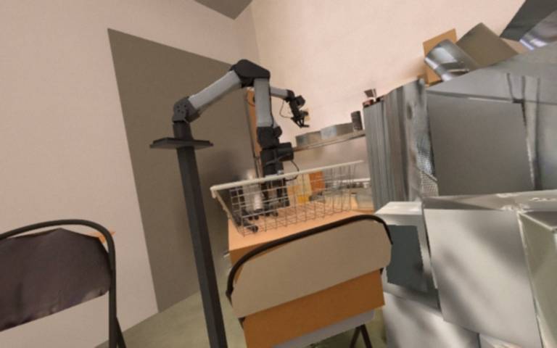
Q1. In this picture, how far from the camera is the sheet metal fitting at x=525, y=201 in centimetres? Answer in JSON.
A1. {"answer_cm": 50.6}

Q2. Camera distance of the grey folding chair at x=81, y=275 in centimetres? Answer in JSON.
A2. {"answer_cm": 71.0}

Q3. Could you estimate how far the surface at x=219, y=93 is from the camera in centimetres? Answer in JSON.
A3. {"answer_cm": 76.2}

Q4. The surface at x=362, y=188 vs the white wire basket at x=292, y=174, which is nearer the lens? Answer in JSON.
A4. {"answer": "white wire basket at x=292, y=174"}

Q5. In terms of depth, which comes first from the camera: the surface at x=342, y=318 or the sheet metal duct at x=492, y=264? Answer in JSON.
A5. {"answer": "sheet metal duct at x=492, y=264"}

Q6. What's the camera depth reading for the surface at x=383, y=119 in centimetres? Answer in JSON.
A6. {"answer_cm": 96.8}

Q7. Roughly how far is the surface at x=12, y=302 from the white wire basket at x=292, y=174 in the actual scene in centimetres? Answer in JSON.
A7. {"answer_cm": 94.0}

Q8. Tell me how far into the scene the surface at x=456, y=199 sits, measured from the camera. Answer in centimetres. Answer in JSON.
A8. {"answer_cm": 63.0}

